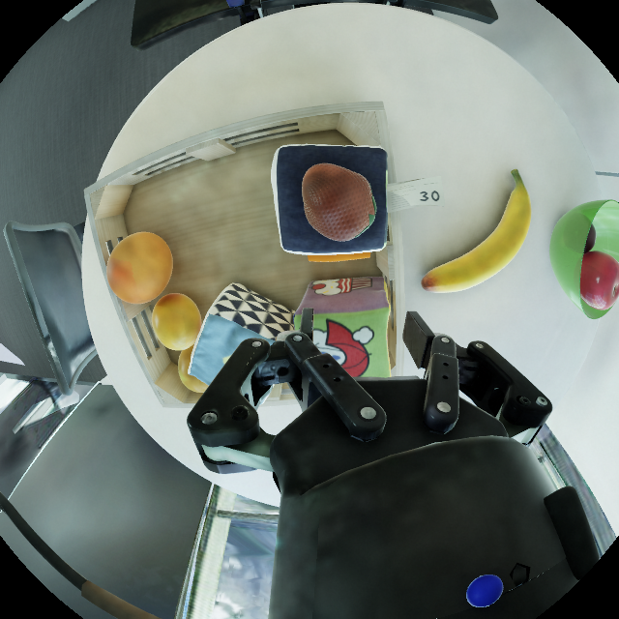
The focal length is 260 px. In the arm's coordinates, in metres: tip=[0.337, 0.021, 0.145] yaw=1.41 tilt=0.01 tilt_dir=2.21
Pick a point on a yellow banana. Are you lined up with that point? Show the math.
Yellow banana: at (463, 267)
Where the gripper would land: (343, 275)
Error right in the picture ≈ 0.122 m
Error up in the picture ≈ 0.023 m
Picture right, in the arm's axes = (cos(yaw), sin(yaw)) = (cos(1.41), sin(1.41)) = (0.160, 0.987)
Picture up, in the arm's axes = (-sin(yaw), cos(yaw)) = (-0.987, 0.160)
Move = error right × picture right + error up × picture up = 0.122 × (0.160, 0.987) + 0.023 × (-0.987, 0.160) = (-0.003, 0.124) m
Target = tip + move = (0.337, 0.021) + (-0.003, 0.124) = (0.334, 0.145) m
Length of the move = √((-0.003)² + 0.124²) = 0.124 m
Lined up (within 0.02 m)? 0.124 ≥ 0.02, so no
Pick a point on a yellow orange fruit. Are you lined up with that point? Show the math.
Yellow orange fruit: at (180, 310)
Where the gripper would land: (343, 275)
Error right in the picture ≈ -0.164 m
Error up in the picture ≈ -0.025 m
Picture right, in the arm's axes = (cos(yaw), sin(yaw)) = (cos(1.41), sin(1.41)) = (0.160, 0.987)
Picture up, in the arm's axes = (-sin(yaw), cos(yaw)) = (-0.987, 0.160)
Move = error right × picture right + error up × picture up = -0.164 × (0.160, 0.987) + (-0.025) × (-0.987, 0.160) = (-0.002, -0.166) m
Target = tip + move = (0.337, 0.021) + (-0.002, -0.166) = (0.335, -0.145) m
Length of the move = √((-0.002)² + (-0.166)²) = 0.166 m
Lined up (within 0.02 m)? 0.166 ≥ 0.02, so no
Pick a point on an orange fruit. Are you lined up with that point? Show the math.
Orange fruit: at (143, 276)
Where the gripper would land: (343, 275)
Error right in the picture ≈ -0.187 m
Error up in the picture ≈ 0.018 m
Picture right, in the arm's axes = (cos(yaw), sin(yaw)) = (cos(1.41), sin(1.41)) = (0.160, 0.987)
Picture up, in the arm's axes = (-sin(yaw), cos(yaw)) = (-0.987, 0.160)
Move = error right × picture right + error up × picture up = -0.187 × (0.160, 0.987) + 0.018 × (-0.987, 0.160) = (-0.048, -0.182) m
Target = tip + move = (0.337, 0.021) + (-0.048, -0.182) = (0.289, -0.161) m
Length of the move = √((-0.048)² + (-0.182)²) = 0.188 m
Lined up (within 0.02 m)? 0.188 ≥ 0.02, so no
